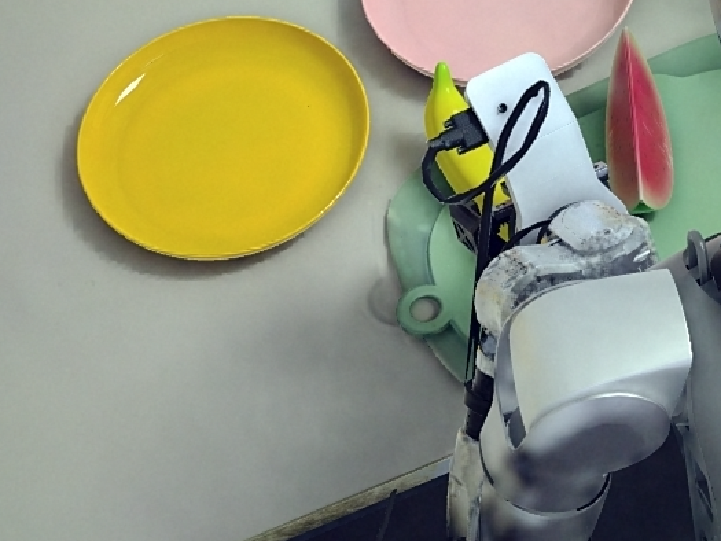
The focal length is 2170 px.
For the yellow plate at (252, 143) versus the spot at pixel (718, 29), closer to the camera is the spot at pixel (718, 29).
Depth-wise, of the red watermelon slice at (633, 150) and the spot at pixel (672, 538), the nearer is the red watermelon slice at (633, 150).
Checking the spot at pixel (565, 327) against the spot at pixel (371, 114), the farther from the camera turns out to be the spot at pixel (371, 114).
